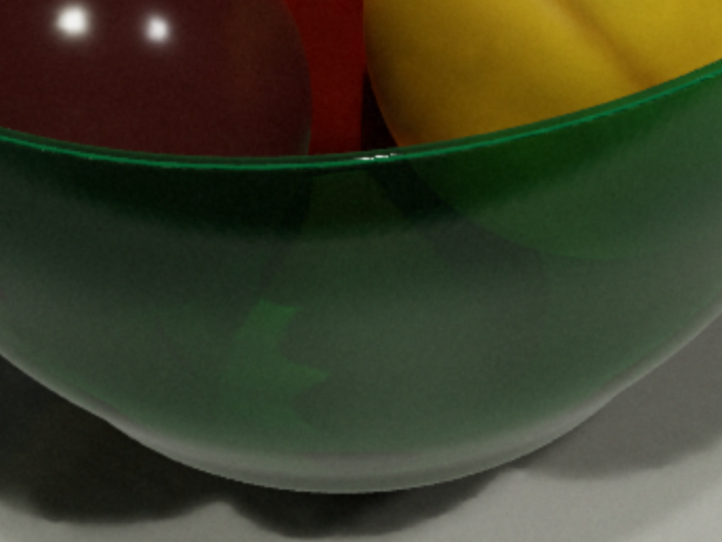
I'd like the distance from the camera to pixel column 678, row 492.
11.9 in.

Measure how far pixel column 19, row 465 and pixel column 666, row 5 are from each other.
4.6 in.

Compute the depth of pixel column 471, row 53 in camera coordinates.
9.9 in.

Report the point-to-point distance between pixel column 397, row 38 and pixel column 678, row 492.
3.1 in.

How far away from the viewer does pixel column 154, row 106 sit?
9.7 in.

